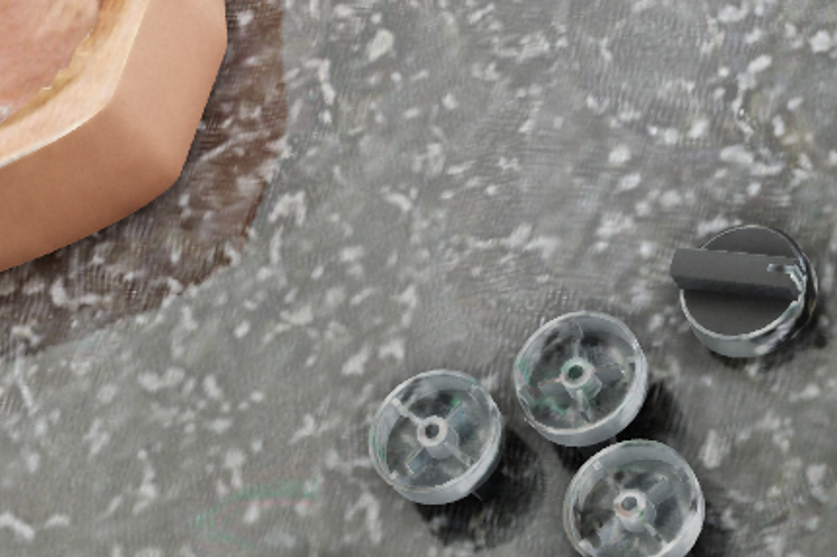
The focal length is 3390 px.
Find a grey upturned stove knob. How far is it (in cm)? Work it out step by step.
Pixel: (568, 360)
Edge pixels: (542, 434), (621, 320)
Size in pixels = √((621 - 542)² + (434 - 320)²) = 139 px
Physical size ≈ 4.3 cm
Depth = focal length × physical size / size in pixels = 3390 × 4.3 / 139 = 104.9 cm
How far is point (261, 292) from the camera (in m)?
1.117
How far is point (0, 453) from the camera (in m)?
1.124
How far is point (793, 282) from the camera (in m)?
1.029
